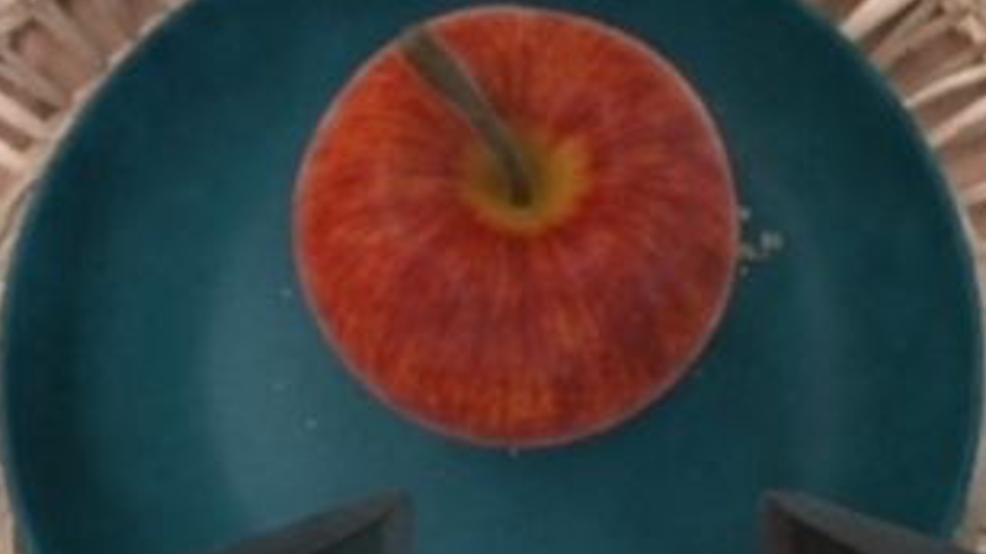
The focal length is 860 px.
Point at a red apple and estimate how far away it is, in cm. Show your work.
Pixel: (501, 200)
Edges: (295, 225), (736, 225)
Size in pixels = 736 - 295 = 441 px
Actual size: about 6.8 cm
Distance from the camera = focal length * actual size / size in pixels = 860 * 6.8 / 441 = 13.3 cm
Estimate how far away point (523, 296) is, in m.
0.122
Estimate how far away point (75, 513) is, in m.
0.169
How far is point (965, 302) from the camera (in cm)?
17.6
